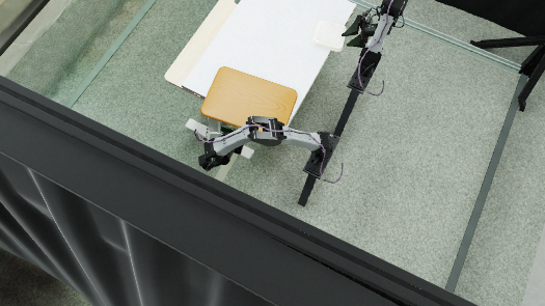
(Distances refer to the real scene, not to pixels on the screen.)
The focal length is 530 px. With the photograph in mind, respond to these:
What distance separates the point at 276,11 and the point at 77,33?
1.364 metres

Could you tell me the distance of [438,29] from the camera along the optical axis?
10.935 ft

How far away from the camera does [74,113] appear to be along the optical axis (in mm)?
828

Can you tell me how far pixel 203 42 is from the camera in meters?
2.424

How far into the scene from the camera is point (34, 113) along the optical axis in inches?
32.39

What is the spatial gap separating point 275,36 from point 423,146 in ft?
3.717

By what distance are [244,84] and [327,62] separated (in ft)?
3.333

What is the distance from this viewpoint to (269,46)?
7.919ft

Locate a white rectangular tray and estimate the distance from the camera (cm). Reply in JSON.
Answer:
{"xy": [324, 31], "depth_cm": 244.3}

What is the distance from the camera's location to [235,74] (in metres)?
2.322

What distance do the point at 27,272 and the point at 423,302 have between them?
2.343 metres

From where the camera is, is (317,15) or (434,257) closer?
(317,15)

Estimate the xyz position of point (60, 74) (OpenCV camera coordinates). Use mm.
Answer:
(-1231, -459, 3022)

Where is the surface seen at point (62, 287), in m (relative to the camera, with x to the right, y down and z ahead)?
(-1.017, 0.653, 2.571)

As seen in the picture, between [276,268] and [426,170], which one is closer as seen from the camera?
[276,268]

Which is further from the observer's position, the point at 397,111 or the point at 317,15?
the point at 397,111

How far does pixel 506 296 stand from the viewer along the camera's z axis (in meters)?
2.709

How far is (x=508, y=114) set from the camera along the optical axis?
122.33 inches
